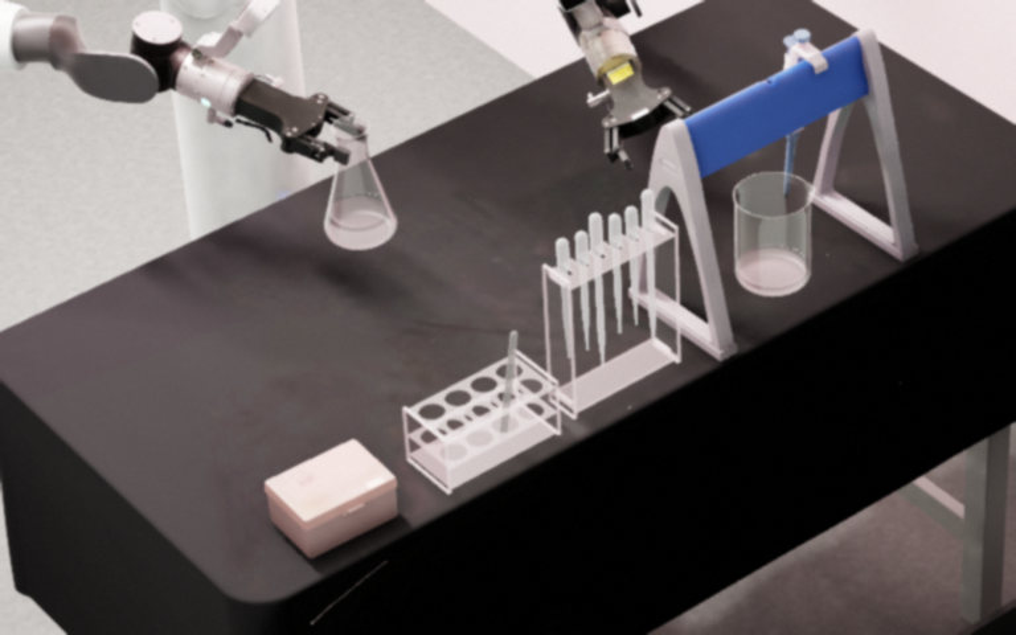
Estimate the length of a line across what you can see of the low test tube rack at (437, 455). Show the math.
Physical size ≈ 18.5 cm
Edges: (407, 460), (558, 383)
Apparent size = √((558 - 407)² + (460 - 383)²) = 169 px
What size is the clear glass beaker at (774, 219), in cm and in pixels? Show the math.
Physical size ≈ 14.3 cm
Edges: (774, 171), (774, 296)
Apparent size = 296 - 171 = 125 px
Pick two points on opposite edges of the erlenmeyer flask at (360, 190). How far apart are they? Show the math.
Physical size ≈ 15.7 cm
Edges: (360, 116), (360, 250)
Apparent size = 250 - 116 = 134 px
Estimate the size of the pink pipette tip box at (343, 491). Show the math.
Physical size ≈ 13.5 cm
Edges: (276, 525), (388, 470)
Apparent size = √((388 - 276)² + (525 - 470)²) = 125 px
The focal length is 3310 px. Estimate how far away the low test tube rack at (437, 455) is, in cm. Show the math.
Distance = focal length × physical size / apparent size = 3310 × 18.5 / 169 = 362.3 cm
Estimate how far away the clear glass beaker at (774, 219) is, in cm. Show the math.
Distance = focal length × physical size / apparent size = 3310 × 14.3 / 125 = 378.7 cm
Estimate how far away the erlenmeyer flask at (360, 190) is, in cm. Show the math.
Distance = focal length × physical size / apparent size = 3310 × 15.7 / 134 = 387.8 cm
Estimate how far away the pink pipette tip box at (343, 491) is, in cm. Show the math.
Distance = focal length × physical size / apparent size = 3310 × 13.5 / 125 = 357.5 cm
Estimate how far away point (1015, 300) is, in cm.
402.1
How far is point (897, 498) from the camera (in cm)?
464.7
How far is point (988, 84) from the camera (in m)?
4.532
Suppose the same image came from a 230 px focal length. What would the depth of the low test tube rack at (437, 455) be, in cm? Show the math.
Distance = focal length × physical size / apparent size = 230 × 18.5 / 169 = 25.2 cm
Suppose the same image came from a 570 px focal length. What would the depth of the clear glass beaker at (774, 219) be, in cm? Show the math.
Distance = focal length × physical size / apparent size = 570 × 14.3 / 125 = 65.2 cm
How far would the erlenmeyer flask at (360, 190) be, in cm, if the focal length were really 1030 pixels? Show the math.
Distance = focal length × physical size / apparent size = 1030 × 15.7 / 134 = 120.7 cm
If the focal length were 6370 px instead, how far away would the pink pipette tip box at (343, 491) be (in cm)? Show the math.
Distance = focal length × physical size / apparent size = 6370 × 13.5 / 125 = 688.0 cm
